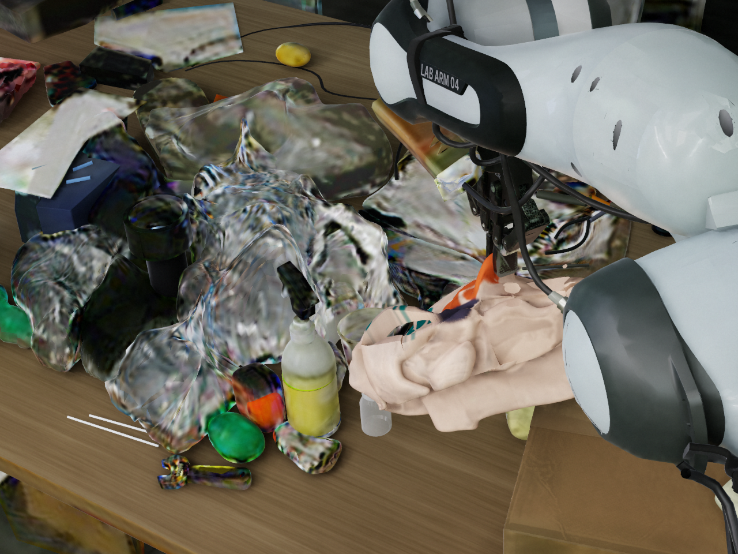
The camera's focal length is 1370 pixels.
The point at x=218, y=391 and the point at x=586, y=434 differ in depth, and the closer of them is the point at x=586, y=434.
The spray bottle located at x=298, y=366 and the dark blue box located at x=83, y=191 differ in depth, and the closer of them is the spray bottle.
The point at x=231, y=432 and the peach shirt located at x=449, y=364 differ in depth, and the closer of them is the peach shirt located at x=449, y=364.
